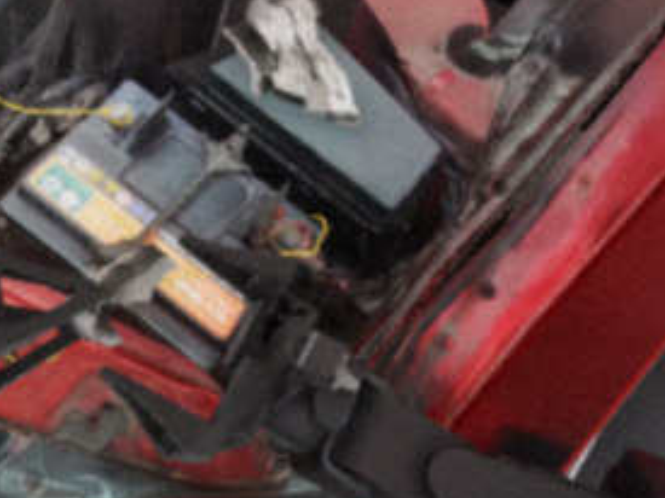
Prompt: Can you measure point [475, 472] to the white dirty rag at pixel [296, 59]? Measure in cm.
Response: ~42.1 centimetres.

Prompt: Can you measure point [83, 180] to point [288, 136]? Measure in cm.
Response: ~18.2 centimetres.

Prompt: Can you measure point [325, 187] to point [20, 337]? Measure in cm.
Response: ~42.7 centimetres.

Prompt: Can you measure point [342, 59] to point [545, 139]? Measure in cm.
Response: ~20.1 centimetres.

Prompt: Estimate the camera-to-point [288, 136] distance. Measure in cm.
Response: ~106.4 centimetres.

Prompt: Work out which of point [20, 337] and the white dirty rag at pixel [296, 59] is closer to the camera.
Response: Point [20, 337].

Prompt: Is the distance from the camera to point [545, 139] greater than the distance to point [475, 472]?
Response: Yes.

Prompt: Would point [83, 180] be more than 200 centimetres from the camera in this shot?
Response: No.

